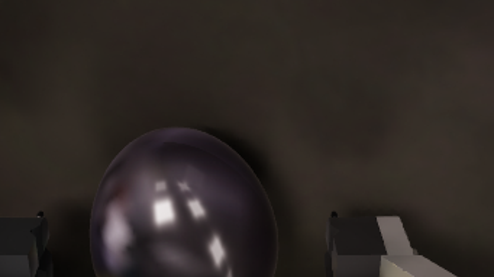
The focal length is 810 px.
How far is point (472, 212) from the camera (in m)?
0.18
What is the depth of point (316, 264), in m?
0.20
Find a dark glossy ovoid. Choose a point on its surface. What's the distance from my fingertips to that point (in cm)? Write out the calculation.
Where the fingertips would meet: pixel (187, 244), depth ~ 17.1 cm
Dark glossy ovoid: pixel (191, 264), depth ~ 15.2 cm
Ahead = object depth - fingertip depth = 15.2 - 17.1 = -1.9 cm
Right of the fingertips ~ 0.2 cm
Down from the fingertips ~ 0.1 cm
Straight-line distance = sqrt(ahead**2 + right**2 + down**2) = sqrt((-1.9)**2 + 0.2**2 + 0.1**2) = 1.9 cm
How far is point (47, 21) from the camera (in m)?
0.17
